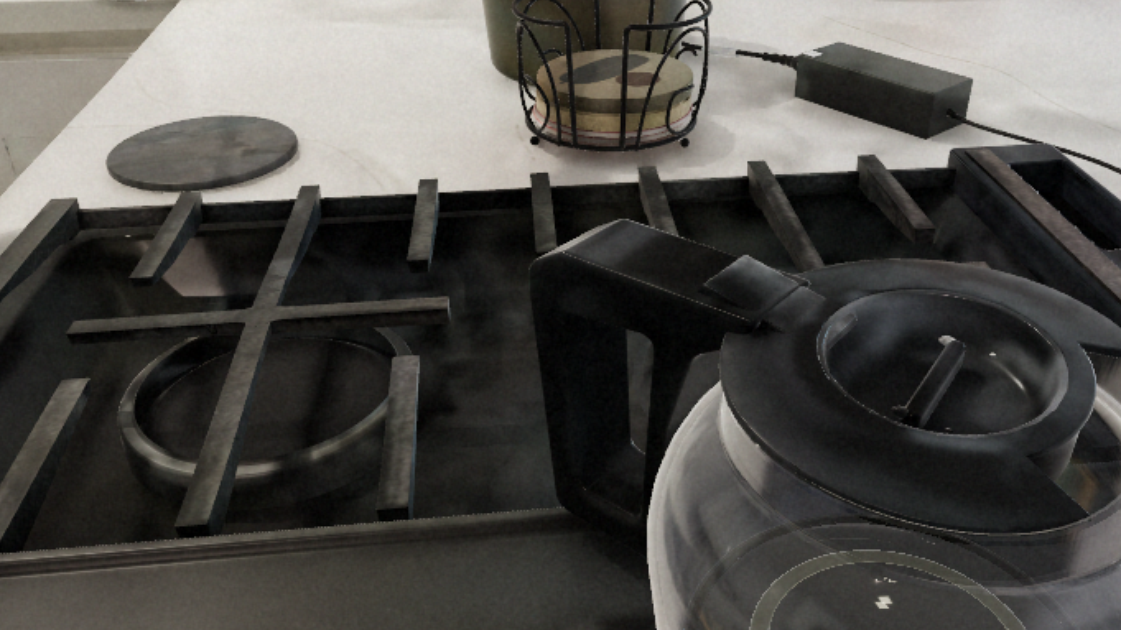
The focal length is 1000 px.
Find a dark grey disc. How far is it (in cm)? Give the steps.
Position in the image: (198, 145)
Opposite edges: (107, 167), (297, 139)
Size in pixels = √((297 − 107)² + (167 − 139)²) = 192 px
Physical size ≈ 11.0 cm
Depth = focal length × physical size ÷ size in pixels = 1000 × 11.0 ÷ 192 = 57.3 cm
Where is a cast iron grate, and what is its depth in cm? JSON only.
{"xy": [43, 232], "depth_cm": 47.4}
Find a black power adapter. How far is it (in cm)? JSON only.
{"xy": [863, 89], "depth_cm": 66.9}
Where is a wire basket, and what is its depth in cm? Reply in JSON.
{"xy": [596, 22], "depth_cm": 67.4}
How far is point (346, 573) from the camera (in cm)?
29.5
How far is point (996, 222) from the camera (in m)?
0.51
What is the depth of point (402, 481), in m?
0.32
